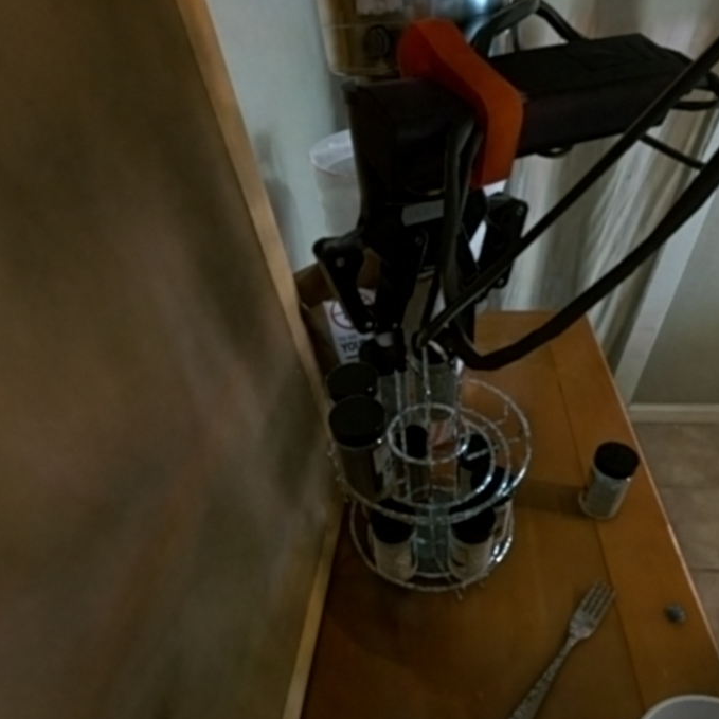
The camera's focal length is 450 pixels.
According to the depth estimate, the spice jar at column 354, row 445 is 33 cm from the camera.
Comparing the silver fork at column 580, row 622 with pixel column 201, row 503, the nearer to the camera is pixel column 201, row 503.
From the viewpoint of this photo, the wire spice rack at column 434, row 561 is 46 cm away.
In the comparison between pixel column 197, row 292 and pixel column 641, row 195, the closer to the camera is pixel column 197, row 292.
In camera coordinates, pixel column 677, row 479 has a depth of 147 cm.
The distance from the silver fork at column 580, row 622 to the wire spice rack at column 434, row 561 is 16 cm.
